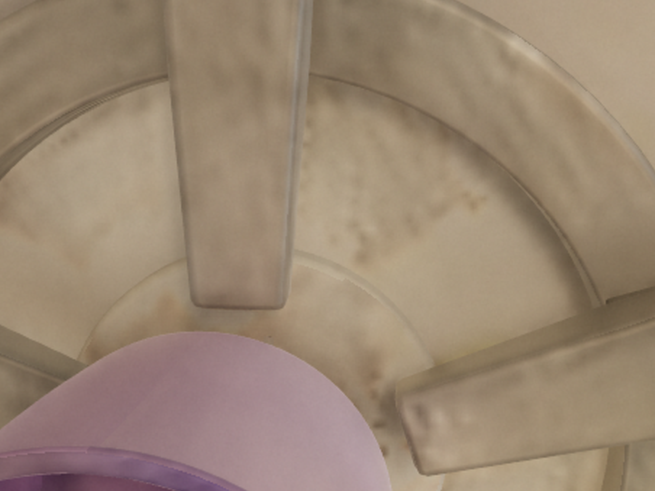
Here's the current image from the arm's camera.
Would pixel [36, 44] be more than 6cm from the camera in this shot? (Y/N)
Y
Find the depth of pixel [520, 229]. Use centimetres.
15.2cm
depth of pixel [44, 51]
Use centimetres.
14.4cm
At what distance from the camera does pixel [168, 362] appear in centimetres?
11.0cm
depth of pixel [551, 21]
Use centimetres.
14.8cm
From pixel [168, 362], how far is pixel [36, 44] in centimetres?
5.5cm
